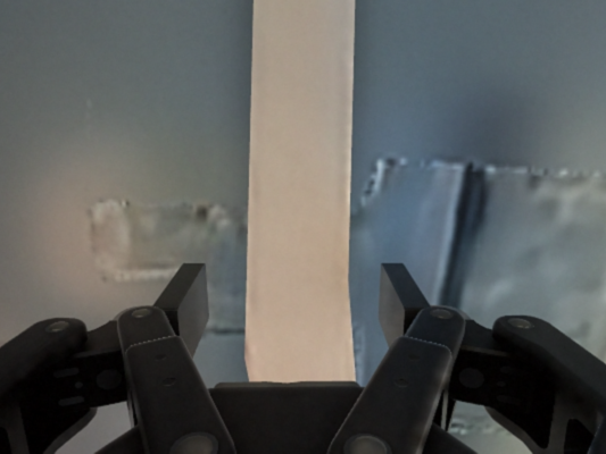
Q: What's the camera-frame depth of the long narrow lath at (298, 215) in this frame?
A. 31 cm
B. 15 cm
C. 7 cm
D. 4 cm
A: B.
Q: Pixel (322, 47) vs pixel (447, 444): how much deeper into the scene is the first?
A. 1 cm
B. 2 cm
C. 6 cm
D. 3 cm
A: C.
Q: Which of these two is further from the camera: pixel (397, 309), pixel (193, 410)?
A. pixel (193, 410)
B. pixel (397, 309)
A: B.
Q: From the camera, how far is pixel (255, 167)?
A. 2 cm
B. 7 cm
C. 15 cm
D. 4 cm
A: C.
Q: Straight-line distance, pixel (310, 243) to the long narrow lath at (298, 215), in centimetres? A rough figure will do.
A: 1 cm
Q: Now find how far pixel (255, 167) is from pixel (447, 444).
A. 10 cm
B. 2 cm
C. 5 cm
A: A.
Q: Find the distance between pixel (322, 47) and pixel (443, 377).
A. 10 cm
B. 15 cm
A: A.
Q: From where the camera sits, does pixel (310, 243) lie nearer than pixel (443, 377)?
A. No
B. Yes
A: A.
